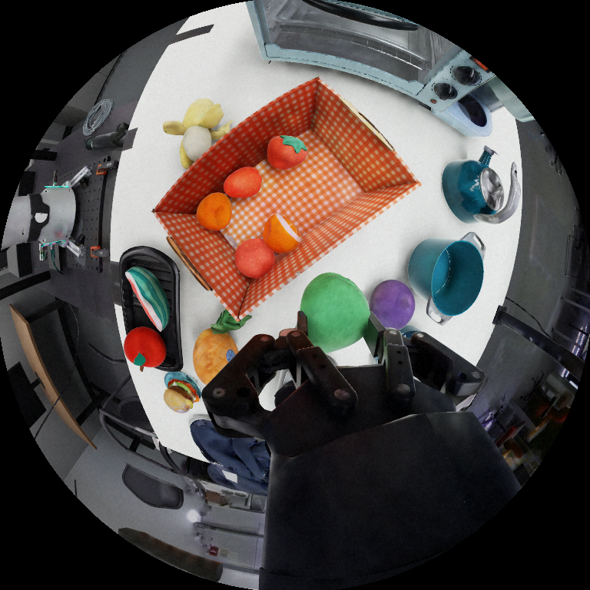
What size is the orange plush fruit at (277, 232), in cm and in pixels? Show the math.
Real size: about 5.2 cm
Edge pixels: (266, 221), (294, 249)
Size in pixels = sqrt((294 - 266)^2 + (249 - 221)^2) = 40 px
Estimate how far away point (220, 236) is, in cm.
28.3
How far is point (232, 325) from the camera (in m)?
0.310
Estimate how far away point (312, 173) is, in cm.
26.0
